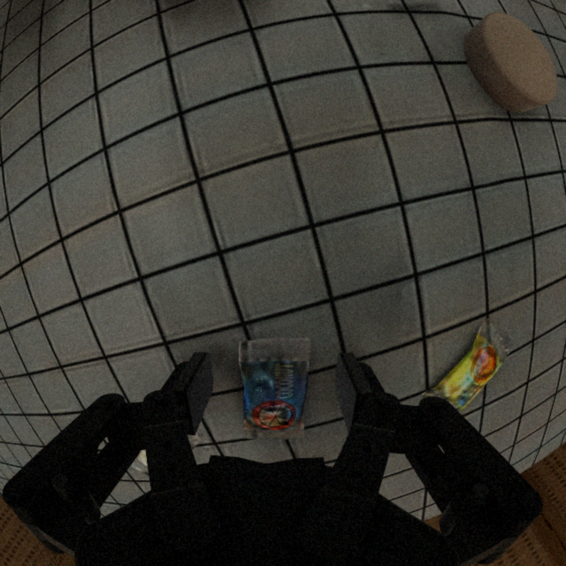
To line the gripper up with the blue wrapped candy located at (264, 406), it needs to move 0.6 cm left.
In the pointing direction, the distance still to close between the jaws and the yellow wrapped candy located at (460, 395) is 1.2 cm.
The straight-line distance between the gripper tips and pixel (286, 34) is 17.4 cm.
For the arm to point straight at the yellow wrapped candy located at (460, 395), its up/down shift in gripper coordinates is 3.4 cm down.
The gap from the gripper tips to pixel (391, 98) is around 15.1 cm.
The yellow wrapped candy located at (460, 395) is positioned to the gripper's right.
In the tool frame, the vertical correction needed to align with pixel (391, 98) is 13.7 cm up.
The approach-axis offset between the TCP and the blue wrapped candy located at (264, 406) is 1.1 cm.
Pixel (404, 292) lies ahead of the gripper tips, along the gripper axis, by 1.9 cm.
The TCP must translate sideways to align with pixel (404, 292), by 6.9 cm right.
